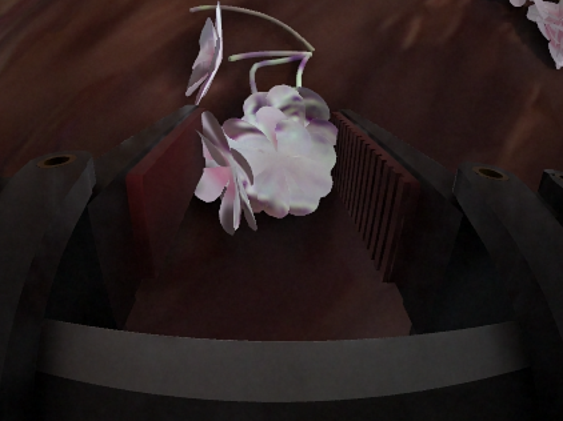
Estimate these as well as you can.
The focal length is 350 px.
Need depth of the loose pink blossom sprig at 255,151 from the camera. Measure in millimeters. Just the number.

118

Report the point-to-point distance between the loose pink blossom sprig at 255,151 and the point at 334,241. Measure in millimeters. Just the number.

43

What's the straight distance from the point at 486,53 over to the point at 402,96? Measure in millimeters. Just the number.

67

